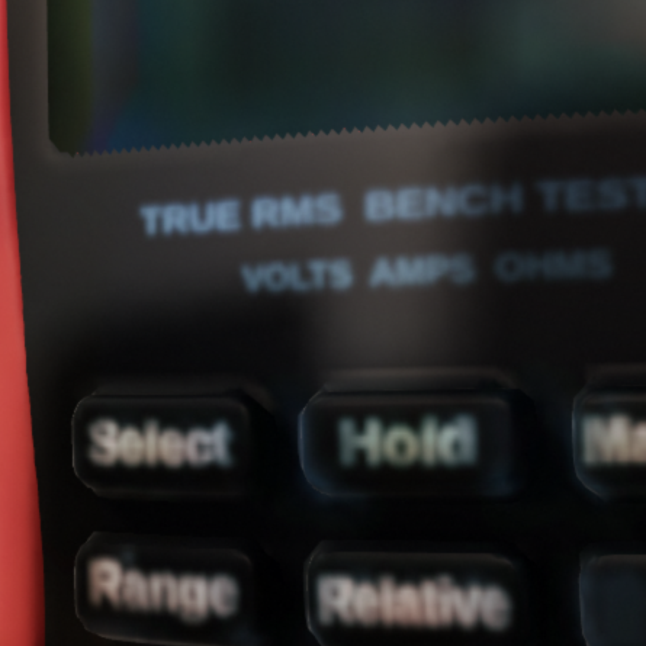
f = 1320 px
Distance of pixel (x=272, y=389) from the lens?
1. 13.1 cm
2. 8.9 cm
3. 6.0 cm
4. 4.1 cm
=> 2. 8.9 cm
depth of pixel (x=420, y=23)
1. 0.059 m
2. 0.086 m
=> 2. 0.086 m
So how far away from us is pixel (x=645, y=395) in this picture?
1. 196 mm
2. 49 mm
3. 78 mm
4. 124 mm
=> 3. 78 mm
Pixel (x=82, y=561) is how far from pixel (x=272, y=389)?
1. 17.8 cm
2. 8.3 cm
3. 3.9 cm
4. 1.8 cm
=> 4. 1.8 cm
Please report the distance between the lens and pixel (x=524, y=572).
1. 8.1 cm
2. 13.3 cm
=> 1. 8.1 cm
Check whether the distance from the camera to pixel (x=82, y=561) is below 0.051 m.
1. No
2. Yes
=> 1. No
